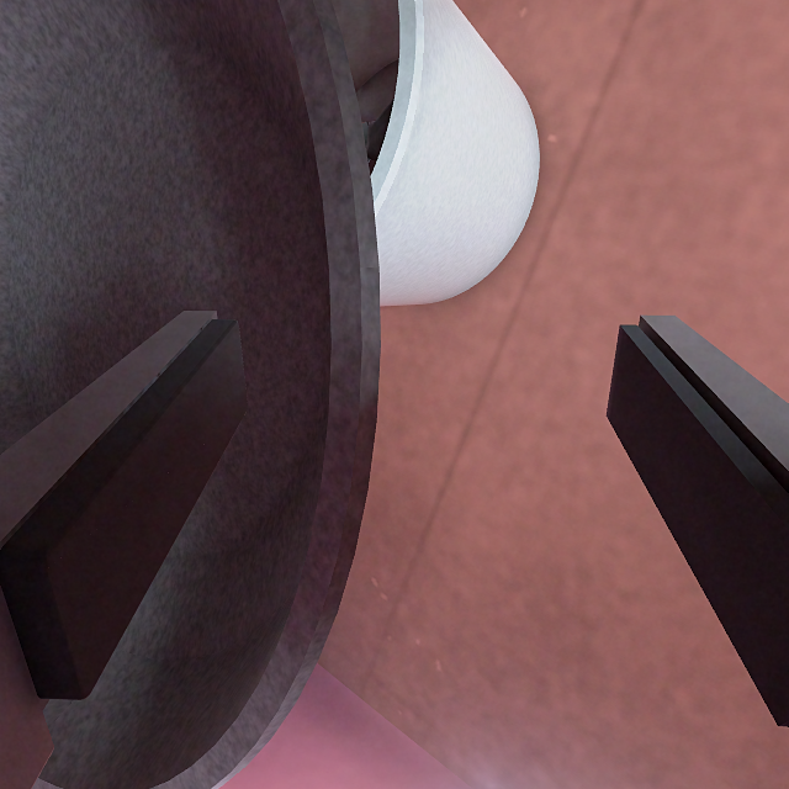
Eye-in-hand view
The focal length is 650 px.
Is point (672, 260) left or right of the gripper, and by how much? I need it in centimeters. Tell me briefly. For point (672, 260): 14.5 cm right.
Ignoring left-right and up-down, how far ahead of the fingers along the approach axis is point (672, 260)? I need it in centimeters. Tell me briefly. That'd be 30.7 cm.
How far does point (323, 384) sit to either side of the jaws? I need it in centimeters. Tell me briefly. Approximately 3.0 cm left.
Figure out the three-component gripper-frame offset to point (711, 710). I need it in centimeters. Tell me briefly. Move 17.4 cm right, 30.0 cm down and 20.0 cm forward.
How far ahead of the fingertips, along the gripper's axis, is point (323, 384)? I need it in centimeters. Tell me briefly. Around 10.4 cm to go.
How far up or down in the gripper frame must the TCP shift to be aligned with point (323, 384)? I need it in centimeters. Tell me briefly. Move 4.9 cm down.
